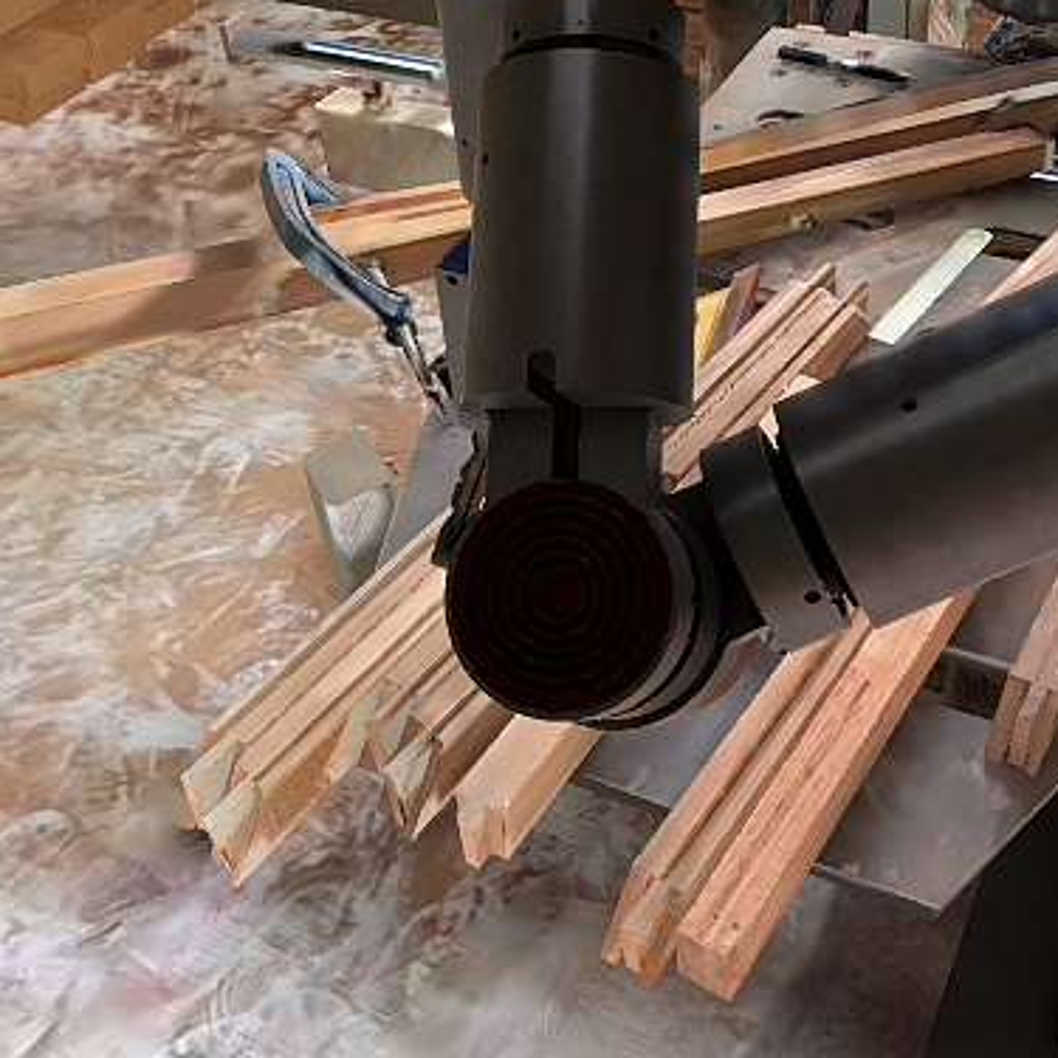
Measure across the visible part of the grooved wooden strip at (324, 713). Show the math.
Actual span: about 4.3 cm
Opposite edges: (304, 694), (360, 747)
Span in the image = sqrt((360 - 304)^2 + (747 - 694)^2) = 77 px
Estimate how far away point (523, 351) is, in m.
0.425
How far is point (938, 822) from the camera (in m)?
0.740
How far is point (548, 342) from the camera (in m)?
0.423
